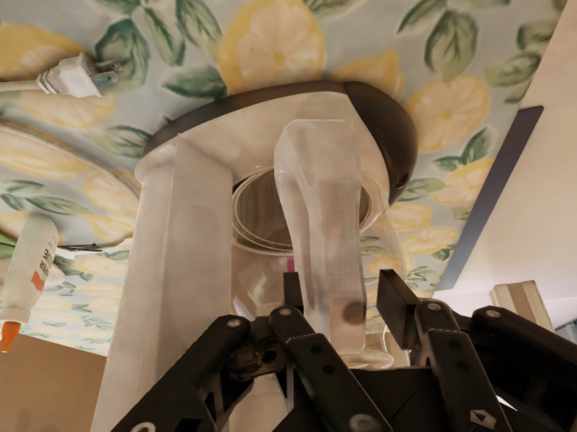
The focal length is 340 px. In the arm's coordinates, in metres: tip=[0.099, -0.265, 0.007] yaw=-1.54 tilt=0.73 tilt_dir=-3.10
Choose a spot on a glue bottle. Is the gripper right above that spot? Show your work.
Glue bottle: at (36, 244)
Where the gripper would land: (335, 270)
Offset right in the picture ≈ -0.283 m
Offset up in the picture ≈ -0.156 m, after correcting for the viewing angle (in raw pixels, the point is above the landing spot)
Picture right, in the arm's axes = (cos(yaw), sin(yaw)) = (cos(-1.54), sin(-1.54)) = (0.031, -1.000)
Picture up, in the arm's axes = (-sin(yaw), cos(yaw)) = (1.000, 0.031)
Move = offset right × picture right + offset up × picture up = -0.283 × (0.031, -1.000) + (-0.156) × (1.000, 0.031) = (-0.165, 0.278) m
New position = tip + move = (0.099, -0.265) + (-0.165, 0.278) = (-0.066, 0.013) m
Length of the move = √((-0.165)² + 0.278²) = 0.323 m
Lined up (within 0.02 m)? 0.323 ≥ 0.02, so no
